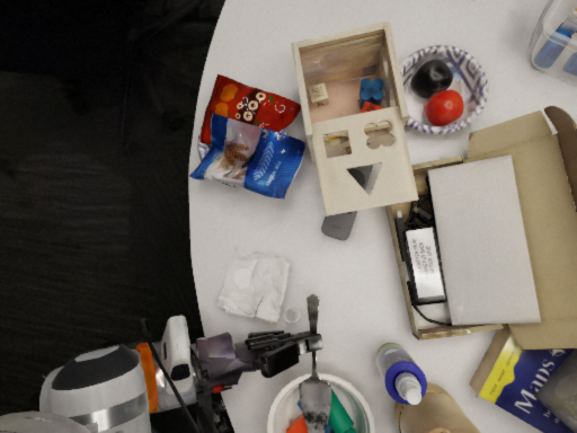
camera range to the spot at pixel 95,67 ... 1010 mm
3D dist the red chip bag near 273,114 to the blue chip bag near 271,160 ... 83 mm
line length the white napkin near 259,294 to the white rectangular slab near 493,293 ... 350 mm
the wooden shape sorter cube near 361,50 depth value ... 591 mm
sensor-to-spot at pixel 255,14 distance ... 730 mm
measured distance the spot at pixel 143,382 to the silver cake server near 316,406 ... 262 mm
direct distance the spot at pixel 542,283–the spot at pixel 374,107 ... 346 mm
